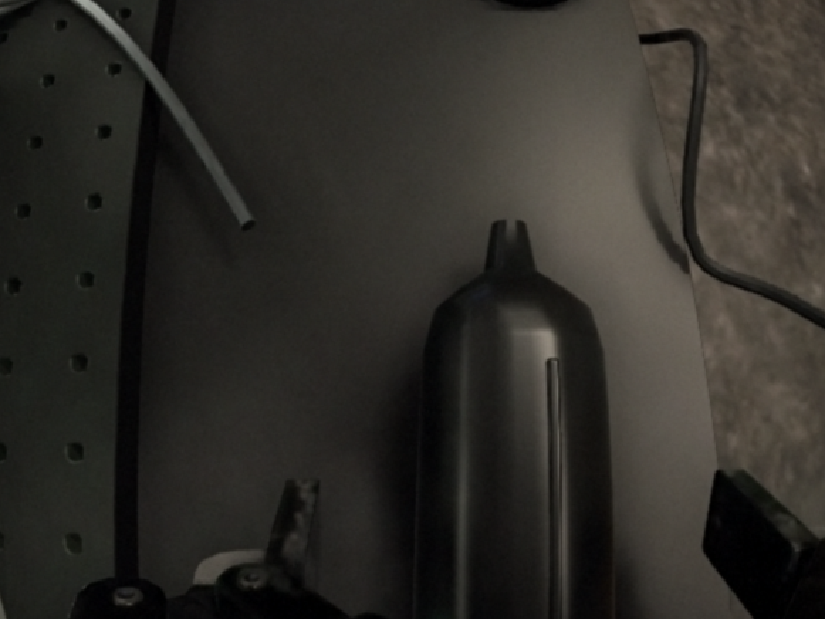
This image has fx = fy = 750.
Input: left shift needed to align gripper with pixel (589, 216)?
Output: No
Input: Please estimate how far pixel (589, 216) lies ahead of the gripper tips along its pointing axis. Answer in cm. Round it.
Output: Estimated 7 cm.
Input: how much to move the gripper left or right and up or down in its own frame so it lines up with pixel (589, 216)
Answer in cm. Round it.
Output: Shift 3 cm to the right and 6 cm up.
